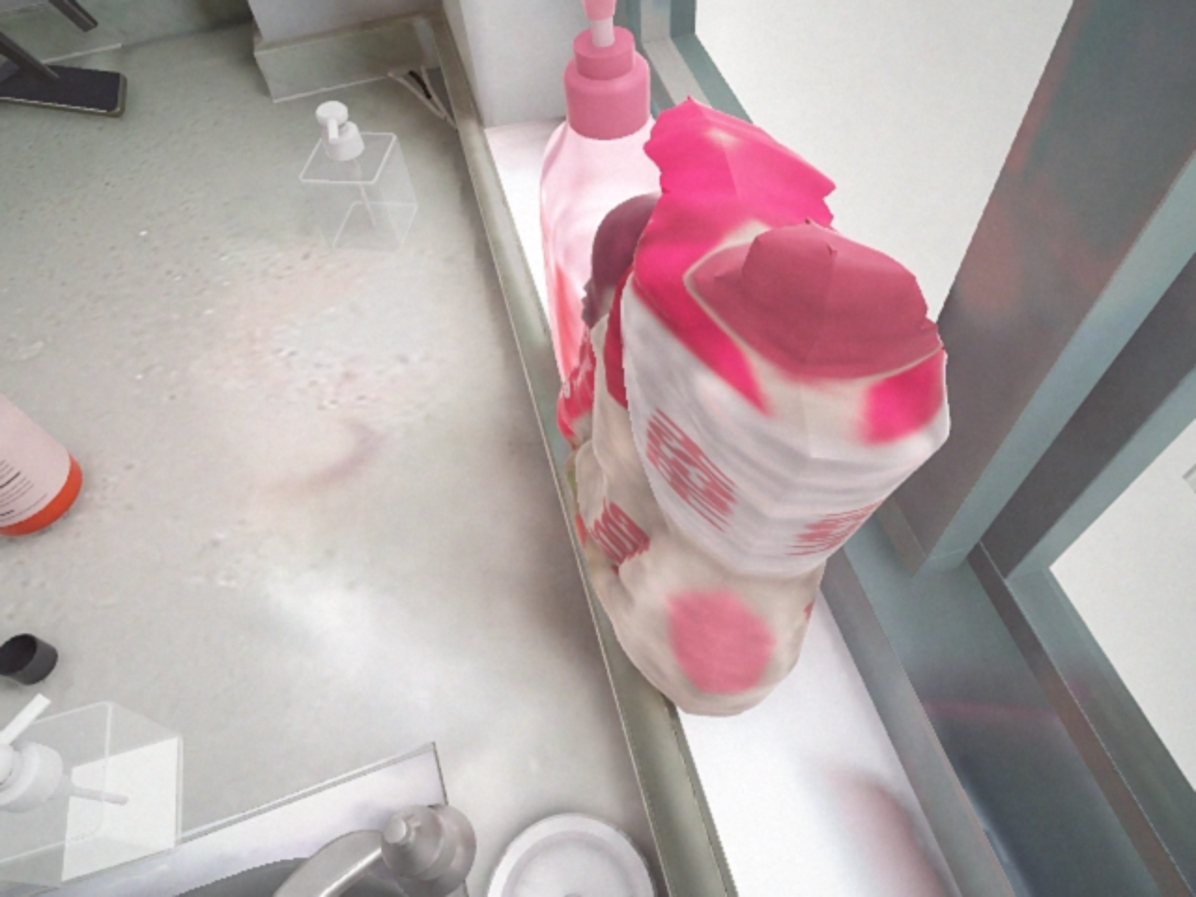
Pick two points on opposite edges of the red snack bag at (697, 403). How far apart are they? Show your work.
True span ≈ 12.1 cm
Opposite edges: (583, 327), (868, 517)
Span in pixels = sqrt((868 - 583)^2 + (517 - 327)^2) = 343 px
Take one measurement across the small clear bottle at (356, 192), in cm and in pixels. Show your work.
True span ≈ 9.2 cm
Opposite edges: (305, 192), (414, 192)
Span in pixels = 414 - 305 = 109 px
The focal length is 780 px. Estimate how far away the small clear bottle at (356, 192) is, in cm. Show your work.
Distance from the camera = focal length * true span / span in pixels = 780 * 9.2 / 109 = 65.8 cm
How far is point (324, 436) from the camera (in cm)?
55.8
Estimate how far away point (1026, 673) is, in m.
0.332
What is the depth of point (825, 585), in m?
0.408
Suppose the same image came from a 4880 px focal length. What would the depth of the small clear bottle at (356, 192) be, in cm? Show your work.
Distance from the camera = focal length * true span / span in pixels = 4880 * 9.2 / 109 = 411.9 cm
